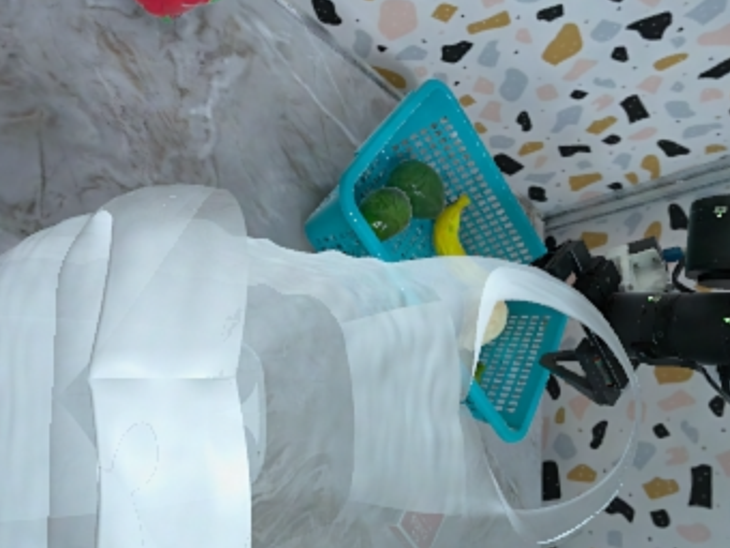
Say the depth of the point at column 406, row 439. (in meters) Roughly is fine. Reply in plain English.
The camera is separated from the point at column 406, row 439 by 0.41 m.

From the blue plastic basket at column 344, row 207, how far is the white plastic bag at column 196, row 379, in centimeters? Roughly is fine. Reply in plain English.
A string stretched from the blue plastic basket at column 344, row 207 to the white plastic bag at column 196, row 379 would measure 41 cm.

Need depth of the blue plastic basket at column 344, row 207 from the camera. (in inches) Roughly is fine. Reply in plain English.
The blue plastic basket at column 344, row 207 lies at roughly 21 in from the camera.

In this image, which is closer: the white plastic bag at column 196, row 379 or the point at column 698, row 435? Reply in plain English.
In the comparison between the white plastic bag at column 196, row 379 and the point at column 698, row 435, the closer to the camera is the white plastic bag at column 196, row 379.

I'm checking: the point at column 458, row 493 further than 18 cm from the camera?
Yes.

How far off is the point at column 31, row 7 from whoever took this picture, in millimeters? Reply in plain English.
The depth of the point at column 31, row 7 is 455 mm.

